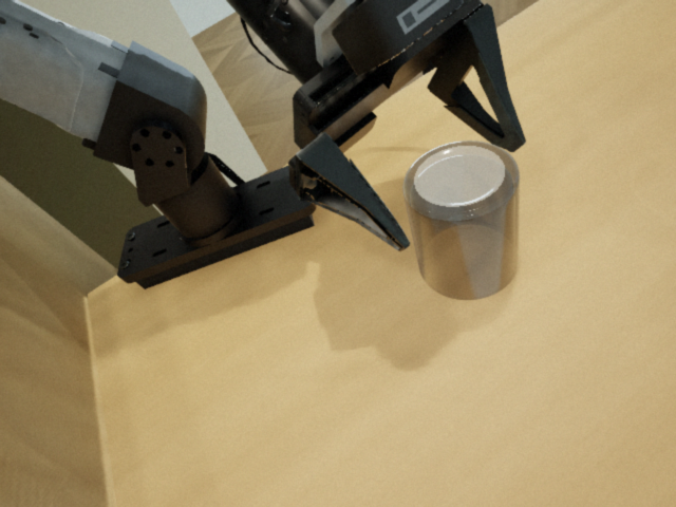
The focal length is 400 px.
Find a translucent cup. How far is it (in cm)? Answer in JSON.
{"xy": [454, 225], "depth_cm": 22.4}
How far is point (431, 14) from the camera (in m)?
0.156
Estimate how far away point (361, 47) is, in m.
0.168
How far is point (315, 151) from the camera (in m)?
0.205
